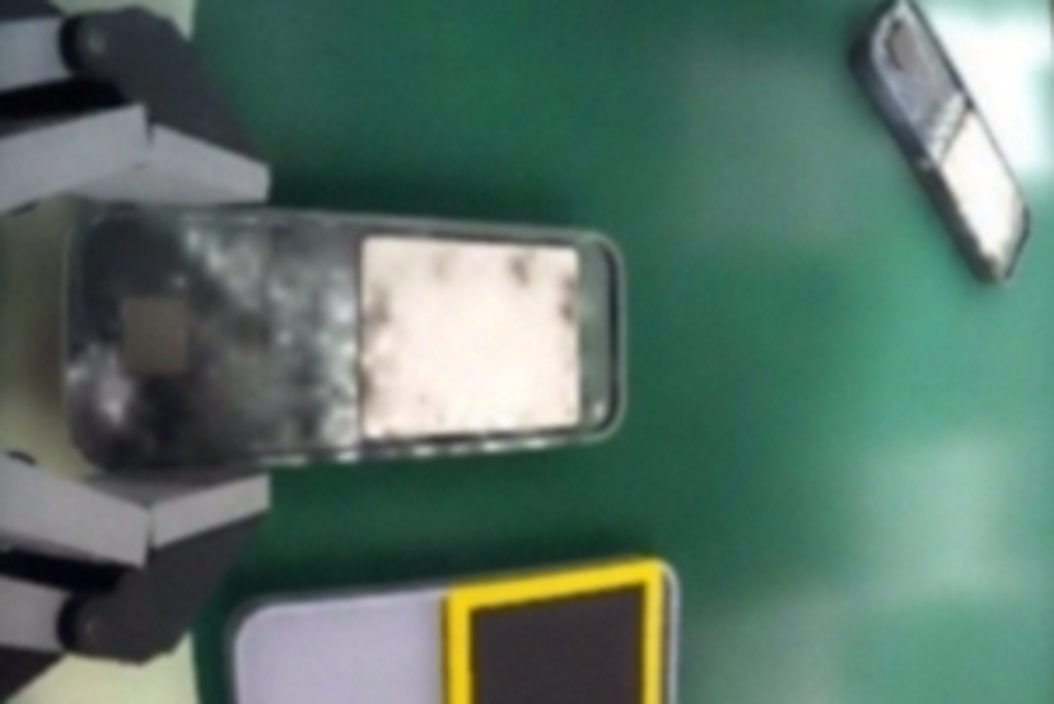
The yellow framed handset located at x=292, y=663 has a depth from the camera of 17.8 cm.
Width-wise, the handset located at x=190, y=330 comes in at 4.7 cm.
The straight-line distance between the handset located at x=190, y=330 and the yellow framed handset located at x=292, y=663 is 7.2 cm.
